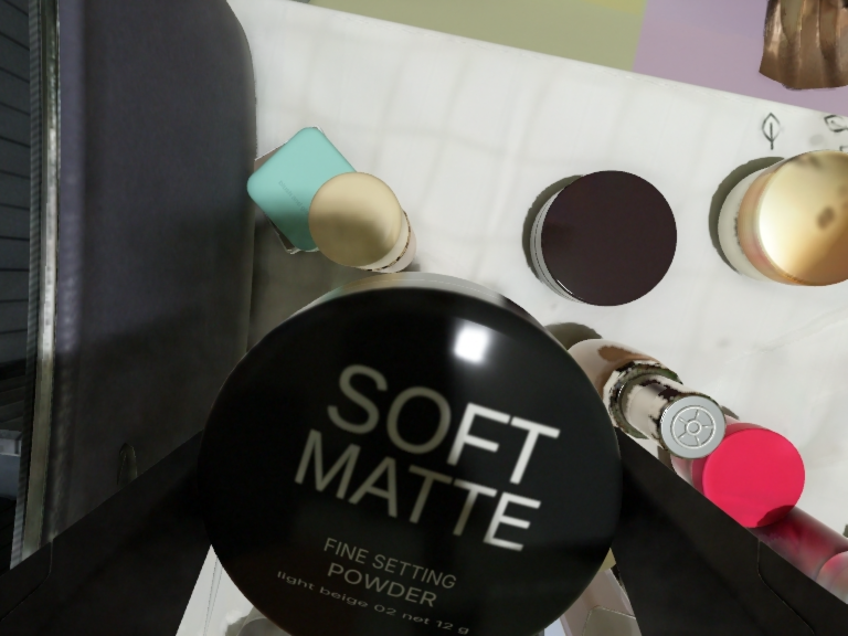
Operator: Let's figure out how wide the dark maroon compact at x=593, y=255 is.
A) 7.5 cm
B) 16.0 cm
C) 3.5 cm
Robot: A)
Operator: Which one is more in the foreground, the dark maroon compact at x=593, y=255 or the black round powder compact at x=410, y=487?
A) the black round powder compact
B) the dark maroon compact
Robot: A)
